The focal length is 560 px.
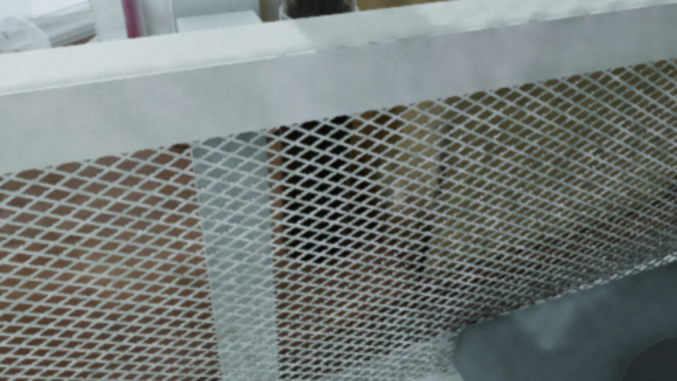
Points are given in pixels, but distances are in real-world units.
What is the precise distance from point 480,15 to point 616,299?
0.282 feet

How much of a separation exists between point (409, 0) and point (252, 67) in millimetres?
102

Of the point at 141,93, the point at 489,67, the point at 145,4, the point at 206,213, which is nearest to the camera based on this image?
the point at 141,93

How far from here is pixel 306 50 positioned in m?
0.079

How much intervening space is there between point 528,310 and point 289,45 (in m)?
0.091

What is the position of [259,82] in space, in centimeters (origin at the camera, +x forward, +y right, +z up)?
(7.8, -1.1, 1.5)

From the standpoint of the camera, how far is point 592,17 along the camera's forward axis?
0.312ft

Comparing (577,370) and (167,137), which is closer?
(167,137)

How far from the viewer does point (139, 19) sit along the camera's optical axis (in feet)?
0.731

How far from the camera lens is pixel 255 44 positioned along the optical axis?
7.7 cm

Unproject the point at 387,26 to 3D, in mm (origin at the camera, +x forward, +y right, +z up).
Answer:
(84, 7, 24)

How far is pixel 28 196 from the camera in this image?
0.245 ft

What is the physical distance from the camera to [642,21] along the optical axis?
0.100 metres

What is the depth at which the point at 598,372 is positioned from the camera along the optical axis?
0.123 m

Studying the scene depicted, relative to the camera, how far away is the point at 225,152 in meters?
0.083

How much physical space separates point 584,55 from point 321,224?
0.107 metres

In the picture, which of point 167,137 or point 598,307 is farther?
point 598,307
